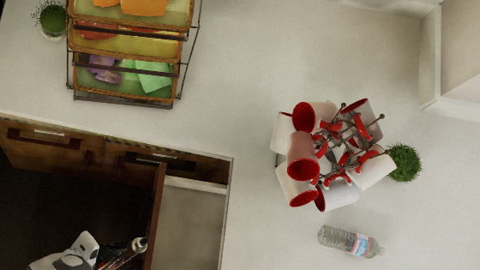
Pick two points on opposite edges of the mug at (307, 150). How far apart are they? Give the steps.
Real span ≈ 12.4 cm
Endpoints: (307, 132), (307, 180)
Span in pixels = 180 − 132 = 48 px
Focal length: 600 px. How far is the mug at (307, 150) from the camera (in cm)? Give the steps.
Distance = focal length × real span ÷ span in pixels = 600 × 12.4 ÷ 48 = 155.0 cm
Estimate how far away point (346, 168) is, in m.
1.514
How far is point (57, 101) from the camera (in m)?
1.752
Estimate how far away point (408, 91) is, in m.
1.972
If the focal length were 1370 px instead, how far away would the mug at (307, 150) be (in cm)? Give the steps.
Distance = focal length × real span ÷ span in pixels = 1370 × 12.4 ÷ 48 = 353.9 cm
